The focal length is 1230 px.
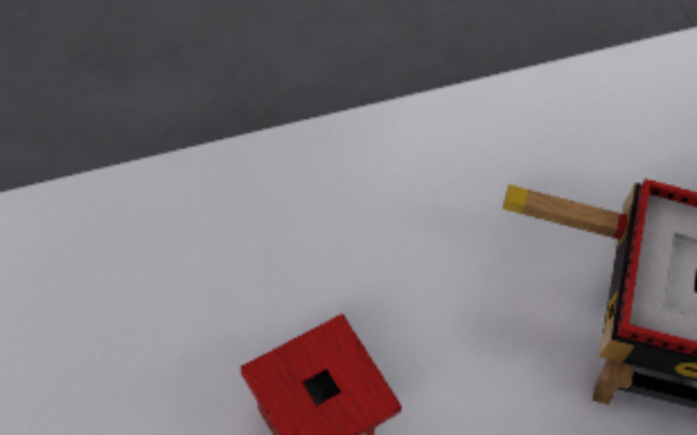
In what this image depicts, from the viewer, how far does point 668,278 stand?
30.47 inches

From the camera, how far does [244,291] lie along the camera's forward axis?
0.833 metres

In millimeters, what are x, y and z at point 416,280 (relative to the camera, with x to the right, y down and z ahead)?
(47, 43, 846)

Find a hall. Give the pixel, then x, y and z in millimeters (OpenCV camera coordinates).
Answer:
[294,382], at (-31, 97, 734)

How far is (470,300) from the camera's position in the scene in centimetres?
84.2

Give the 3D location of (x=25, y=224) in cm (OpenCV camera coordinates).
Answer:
(-21.0, 0.5, 84.4)

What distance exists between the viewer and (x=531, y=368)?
822 millimetres

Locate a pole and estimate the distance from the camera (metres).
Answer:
[589, 212], 0.797 metres

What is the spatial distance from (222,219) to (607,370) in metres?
0.281

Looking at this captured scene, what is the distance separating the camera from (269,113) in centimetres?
184.2

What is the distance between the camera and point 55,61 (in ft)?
6.097

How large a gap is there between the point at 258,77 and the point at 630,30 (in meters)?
0.607

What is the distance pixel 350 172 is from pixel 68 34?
1.108m

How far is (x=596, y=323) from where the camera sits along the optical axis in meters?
0.841

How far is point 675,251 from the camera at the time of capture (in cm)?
78.4
